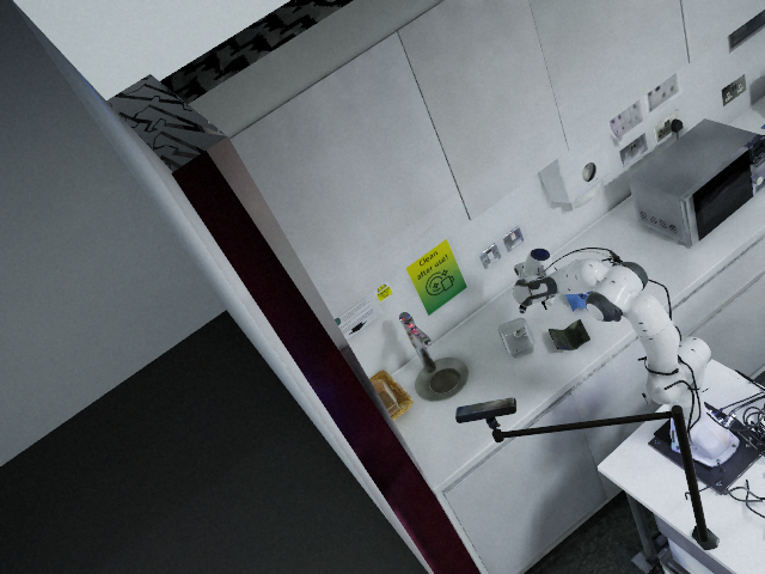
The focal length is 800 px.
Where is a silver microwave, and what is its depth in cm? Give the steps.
Position in the image: (715, 175)
Edge pixels: (672, 143), (731, 214)
Size in pixels = √((731 - 672)² + (214 - 143)²) = 92 px
Real size ≈ 36.8 cm
Distance from the camera = focal length · real size / size in pixels = 800 · 36.8 / 92 = 320.0 cm
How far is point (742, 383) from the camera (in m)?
2.803
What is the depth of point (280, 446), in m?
4.476
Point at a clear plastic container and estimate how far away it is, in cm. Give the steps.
Position in the image: (508, 337)
Edge pixels: (503, 343), (531, 333)
Size in pixels = √((531 - 503)² + (343 - 333)²) = 30 px
Real size ≈ 11.8 cm
Distance from the camera = focal length · real size / size in pixels = 800 · 11.8 / 30 = 314.7 cm
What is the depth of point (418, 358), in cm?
327.6
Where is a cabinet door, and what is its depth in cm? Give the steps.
Position in the image: (512, 500)
Edge pixels: (470, 541), (589, 446)
Size in pixels = √((589 - 470)² + (541 - 446)²) = 152 px
Real size ≈ 59.7 cm
Distance from the camera = focal length · real size / size in pixels = 800 · 59.7 / 152 = 314.2 cm
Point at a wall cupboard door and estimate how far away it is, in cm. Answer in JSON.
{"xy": [464, 53], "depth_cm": 244.0}
